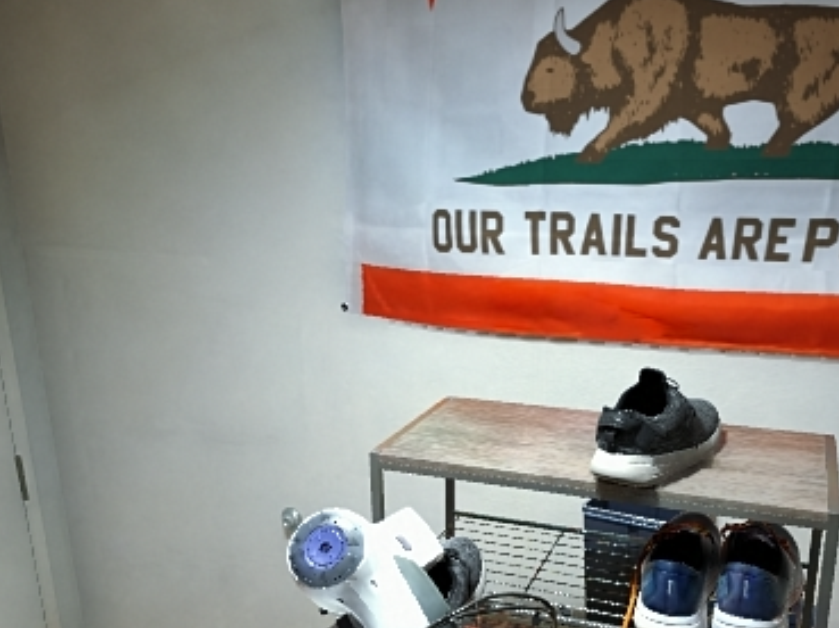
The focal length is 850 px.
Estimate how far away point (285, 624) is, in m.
2.335
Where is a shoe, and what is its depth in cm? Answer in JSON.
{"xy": [640, 444], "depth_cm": 106.3}
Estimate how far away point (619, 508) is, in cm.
180.9
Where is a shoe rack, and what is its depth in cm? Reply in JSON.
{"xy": [528, 435], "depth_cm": 128.7}
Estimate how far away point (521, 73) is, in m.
1.621
